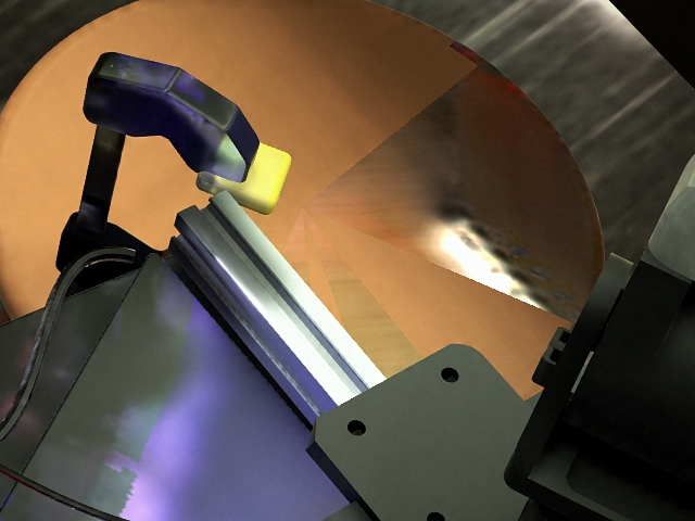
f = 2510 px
**the spot at [652, 277] further from lens than the spot at [328, 63]
a. Yes b. No**
b

**What is the depth value of the spot at [329, 72]?
a. 131 centimetres b. 492 centimetres c. 254 centimetres d. 951 centimetres**
a

**How far away from the viewer does the spot at [376, 66] sit?
a. 132 centimetres b. 204 centimetres c. 86 centimetres**
a

